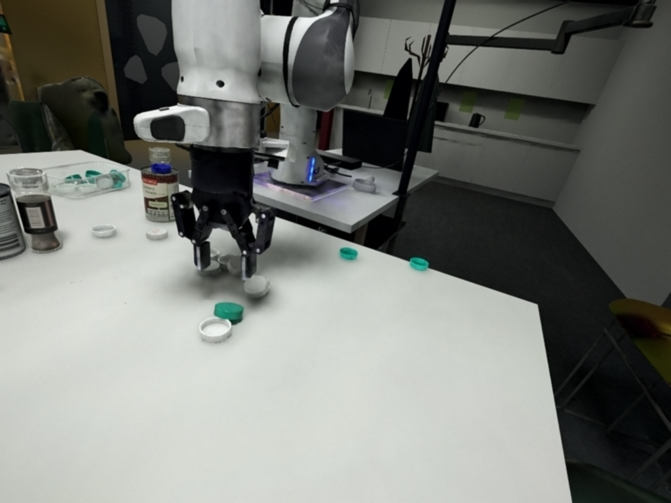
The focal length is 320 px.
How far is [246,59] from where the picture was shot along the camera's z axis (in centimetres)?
32.8

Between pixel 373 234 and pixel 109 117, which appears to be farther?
pixel 109 117

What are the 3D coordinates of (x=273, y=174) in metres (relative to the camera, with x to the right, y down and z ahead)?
(-0.200, -0.249, 1.044)

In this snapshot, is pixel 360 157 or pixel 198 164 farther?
pixel 360 157

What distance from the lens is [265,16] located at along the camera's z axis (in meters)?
0.386

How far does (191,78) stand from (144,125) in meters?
0.066

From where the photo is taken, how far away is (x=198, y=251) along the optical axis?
43.9 cm

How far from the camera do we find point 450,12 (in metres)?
0.957

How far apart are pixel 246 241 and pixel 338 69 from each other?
0.239m

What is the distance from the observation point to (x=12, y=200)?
51.1 cm

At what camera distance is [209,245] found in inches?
17.91

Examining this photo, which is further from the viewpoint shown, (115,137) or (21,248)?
(115,137)

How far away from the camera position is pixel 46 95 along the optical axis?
161.1cm

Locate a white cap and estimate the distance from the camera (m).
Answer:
(211,330), 0.441 m

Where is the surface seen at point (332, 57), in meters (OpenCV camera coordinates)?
(-0.003, -0.218, 0.363)

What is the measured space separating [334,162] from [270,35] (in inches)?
44.80

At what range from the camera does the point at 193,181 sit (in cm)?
38.0

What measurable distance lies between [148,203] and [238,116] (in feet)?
1.569
